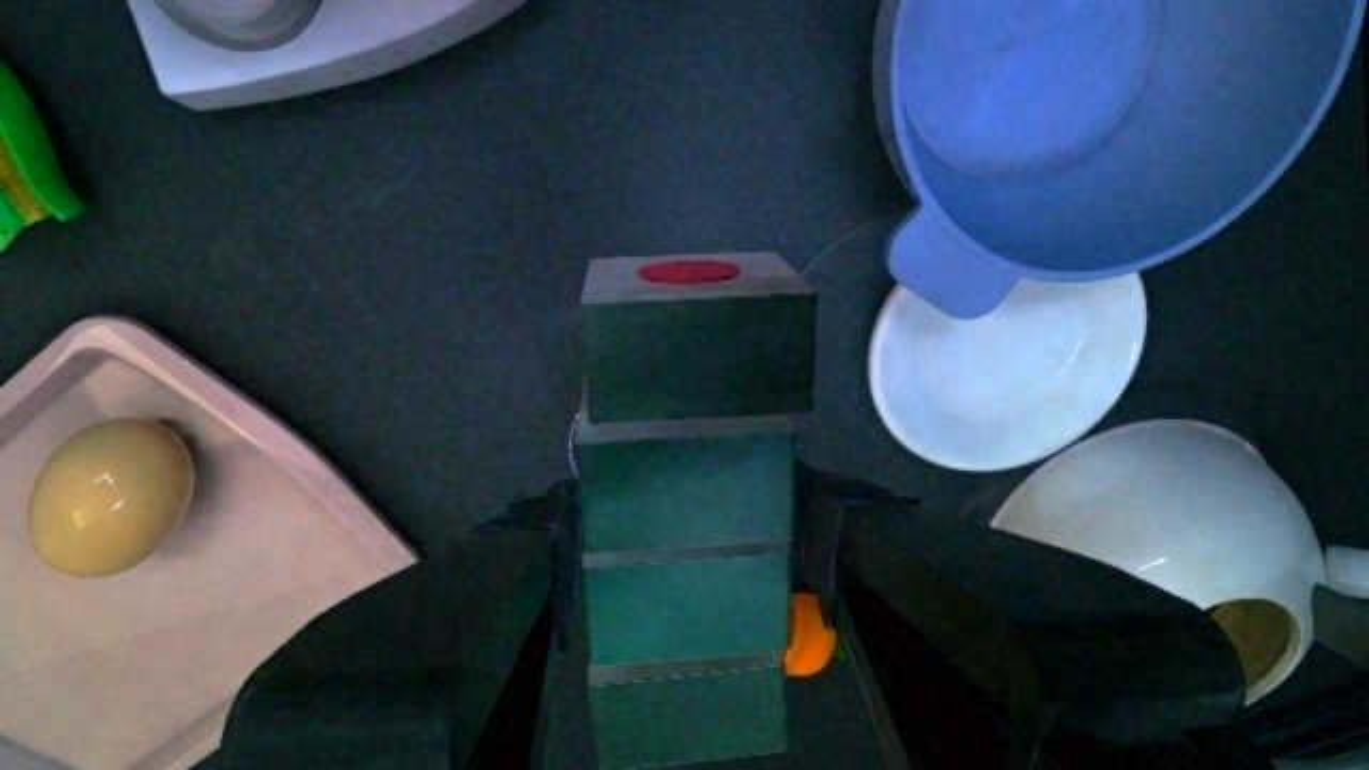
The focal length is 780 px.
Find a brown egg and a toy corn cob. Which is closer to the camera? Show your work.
Brown egg: at (82, 486), depth: about 23.9 cm
Toy corn cob: at (24, 131), depth: about 21.2 cm
Comparison: 21.2 < 23.9
Closer: toy corn cob
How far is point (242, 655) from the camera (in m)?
0.321
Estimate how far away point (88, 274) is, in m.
0.253
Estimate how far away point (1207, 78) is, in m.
0.234
